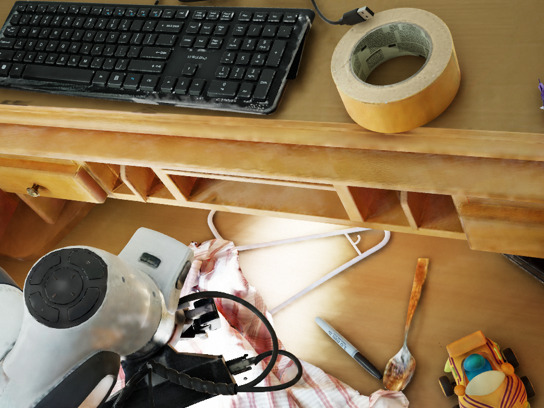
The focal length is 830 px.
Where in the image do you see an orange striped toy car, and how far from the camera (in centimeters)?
(497, 388), 101.3 centimeters

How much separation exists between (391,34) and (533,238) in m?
0.29

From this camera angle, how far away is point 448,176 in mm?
820

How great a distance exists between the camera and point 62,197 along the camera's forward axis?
1287 mm

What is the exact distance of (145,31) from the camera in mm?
988

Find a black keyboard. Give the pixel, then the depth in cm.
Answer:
(70,57), 101.4 cm

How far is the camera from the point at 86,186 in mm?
1225

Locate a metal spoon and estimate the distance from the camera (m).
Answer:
(392, 378), 1.117 m

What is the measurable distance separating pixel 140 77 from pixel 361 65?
0.27m

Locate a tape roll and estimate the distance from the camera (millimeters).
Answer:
(347, 71), 805 millimeters

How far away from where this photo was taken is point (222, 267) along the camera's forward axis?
1.27 meters

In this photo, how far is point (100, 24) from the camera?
1.02 m

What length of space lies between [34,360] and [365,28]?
44.4cm

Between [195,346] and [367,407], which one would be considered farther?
[195,346]

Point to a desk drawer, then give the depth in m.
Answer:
(532, 241), 0.945 m

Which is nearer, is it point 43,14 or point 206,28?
point 206,28

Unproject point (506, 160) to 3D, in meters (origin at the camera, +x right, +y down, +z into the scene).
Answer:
(0.223, -0.042, 0.799)

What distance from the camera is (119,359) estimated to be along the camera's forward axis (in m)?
0.73

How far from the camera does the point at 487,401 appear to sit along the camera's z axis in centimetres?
101.0

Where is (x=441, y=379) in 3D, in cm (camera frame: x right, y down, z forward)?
(21.7, 22.5, 107.2)

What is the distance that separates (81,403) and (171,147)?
0.36 m

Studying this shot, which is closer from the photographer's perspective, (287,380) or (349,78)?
(349,78)

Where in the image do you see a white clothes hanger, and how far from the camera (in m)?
(363,255), 1.230 m
